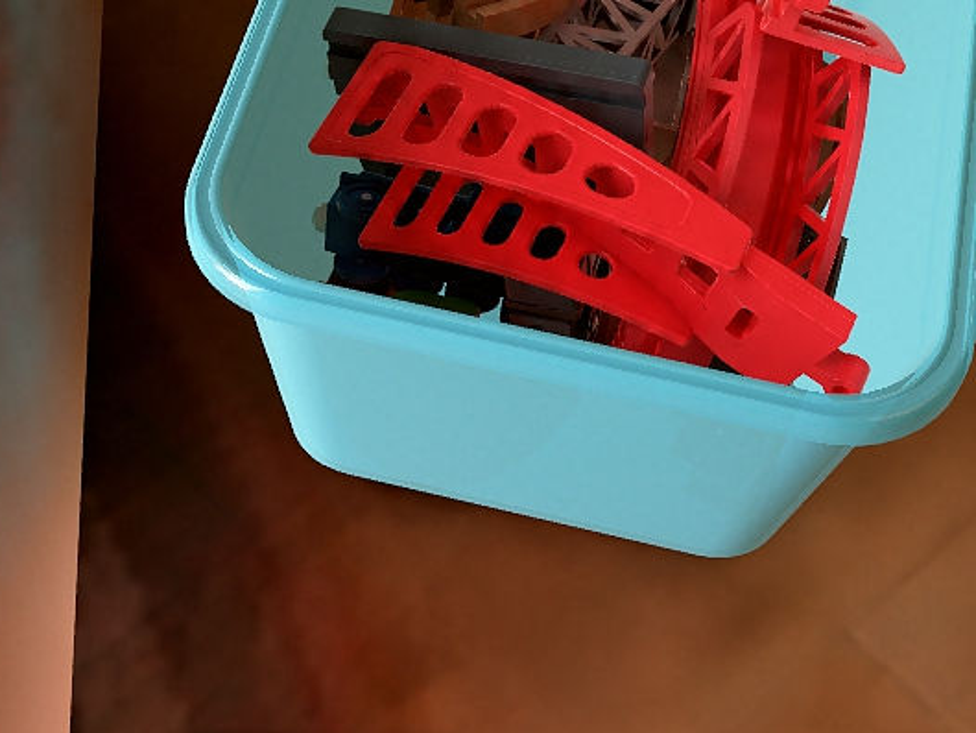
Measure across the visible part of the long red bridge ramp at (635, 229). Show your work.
Real size: about 15.8 cm
Endpoints: (321, 124), (824, 292)
Size in the image = sqrt((824 - 321)^2 + (292 - 124)^2) = 530 px
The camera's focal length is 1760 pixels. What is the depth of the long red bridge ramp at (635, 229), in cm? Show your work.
Distance from the camera = focal length * real size / size in the image = 1760 * 15.8 / 530 = 52.5 cm
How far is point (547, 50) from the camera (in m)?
0.551
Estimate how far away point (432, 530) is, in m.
0.597
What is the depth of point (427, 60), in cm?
54.4
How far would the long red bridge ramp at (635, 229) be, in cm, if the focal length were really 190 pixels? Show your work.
Distance from the camera = focal length * real size / size in the image = 190 * 15.8 / 530 = 5.7 cm
